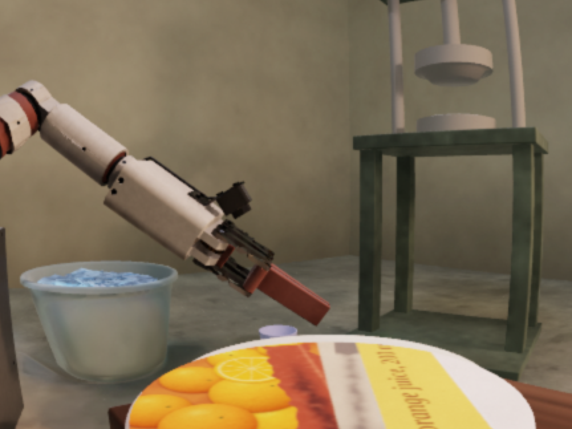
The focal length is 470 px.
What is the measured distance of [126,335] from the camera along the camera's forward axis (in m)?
0.95

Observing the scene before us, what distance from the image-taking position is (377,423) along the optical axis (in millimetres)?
201

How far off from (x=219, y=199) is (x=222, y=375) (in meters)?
0.16

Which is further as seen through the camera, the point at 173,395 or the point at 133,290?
the point at 133,290

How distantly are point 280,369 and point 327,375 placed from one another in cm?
2.9

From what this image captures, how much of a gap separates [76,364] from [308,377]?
2.838 feet

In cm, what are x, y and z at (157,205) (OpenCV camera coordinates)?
(-10.0, -0.7, 35.2)

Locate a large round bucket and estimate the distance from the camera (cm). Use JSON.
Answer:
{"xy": [130, 330], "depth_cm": 95.0}

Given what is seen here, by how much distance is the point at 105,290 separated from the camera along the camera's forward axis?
0.88 metres

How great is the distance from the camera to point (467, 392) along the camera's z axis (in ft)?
0.74

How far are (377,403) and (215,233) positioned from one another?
188mm

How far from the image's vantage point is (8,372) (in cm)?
37.9

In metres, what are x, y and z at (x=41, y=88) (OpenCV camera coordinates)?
(-0.224, -0.114, 0.376)

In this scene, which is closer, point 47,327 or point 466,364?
point 466,364

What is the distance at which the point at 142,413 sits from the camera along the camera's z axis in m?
0.21

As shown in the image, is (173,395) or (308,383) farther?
(308,383)

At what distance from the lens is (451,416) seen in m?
0.20

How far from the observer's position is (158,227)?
1.162 ft
